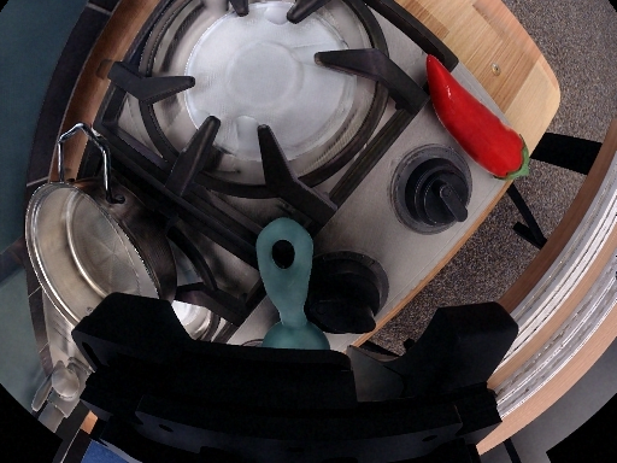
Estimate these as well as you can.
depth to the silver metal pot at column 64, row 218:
4 inches
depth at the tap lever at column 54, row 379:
6 inches
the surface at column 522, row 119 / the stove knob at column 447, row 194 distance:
4 inches
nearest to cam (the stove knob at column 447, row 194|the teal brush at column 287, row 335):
the stove knob
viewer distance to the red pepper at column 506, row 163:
4 inches
